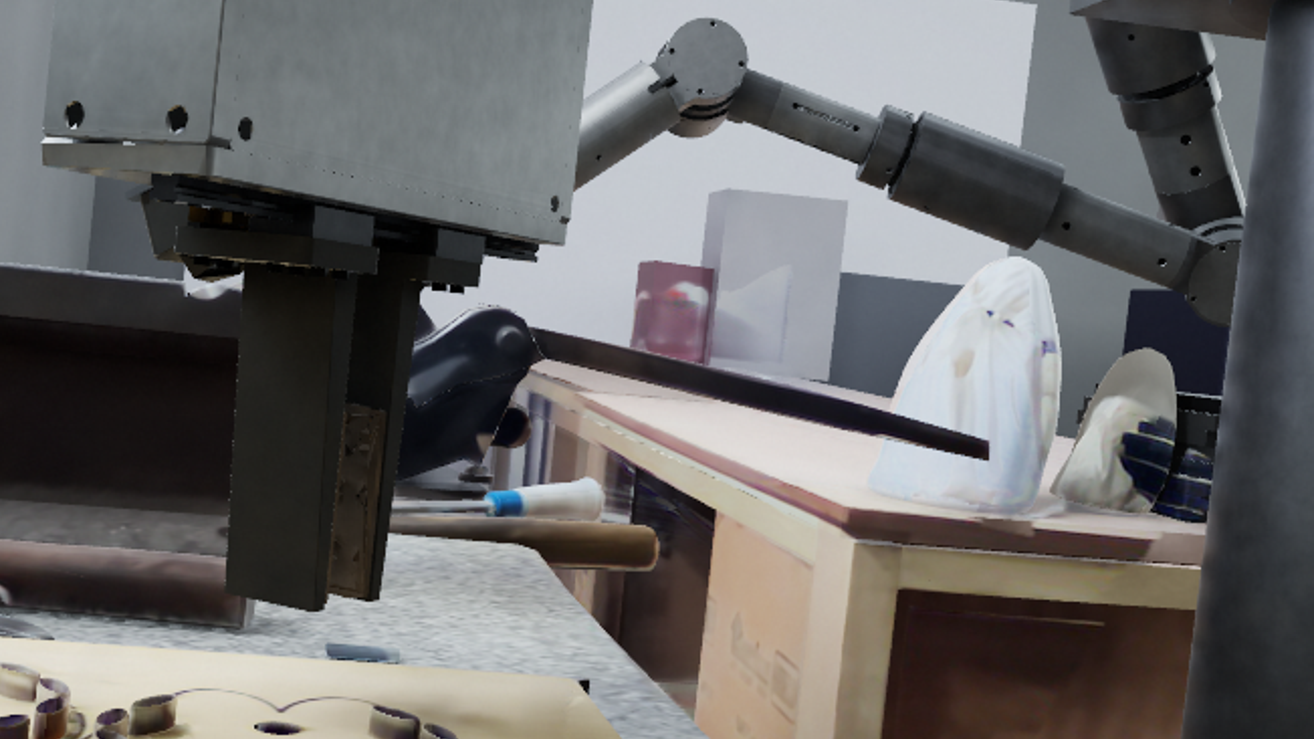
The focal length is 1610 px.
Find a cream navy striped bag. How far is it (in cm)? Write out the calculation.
Location: (1139, 441)
Endpoints: (1097, 506), (1166, 359)
Size in the image = √((1166 − 1097)² + (506 − 359)²) = 162 px
Physical size ≈ 18.5 cm
Depth = focal length × physical size / size in the image = 1610 × 18.5 / 162 = 183.9 cm
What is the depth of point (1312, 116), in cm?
54.9
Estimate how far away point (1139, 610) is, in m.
1.748
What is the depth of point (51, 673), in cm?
38.4
